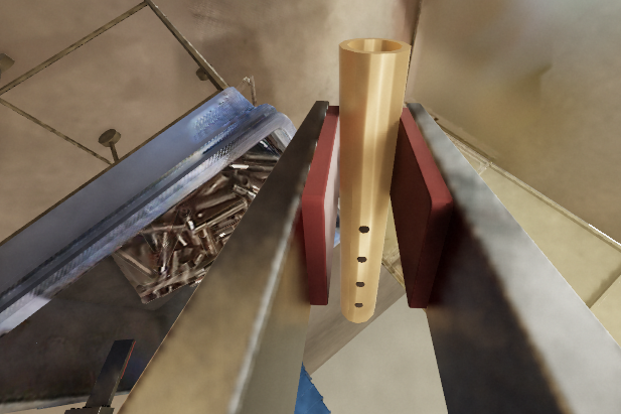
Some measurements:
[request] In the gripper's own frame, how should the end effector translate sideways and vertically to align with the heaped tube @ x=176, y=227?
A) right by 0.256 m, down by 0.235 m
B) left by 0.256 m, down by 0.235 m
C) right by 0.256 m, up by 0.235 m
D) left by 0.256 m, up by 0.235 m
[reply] B
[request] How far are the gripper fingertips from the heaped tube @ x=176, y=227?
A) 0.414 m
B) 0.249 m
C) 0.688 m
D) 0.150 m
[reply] A
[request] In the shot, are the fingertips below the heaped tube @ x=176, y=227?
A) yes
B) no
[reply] B
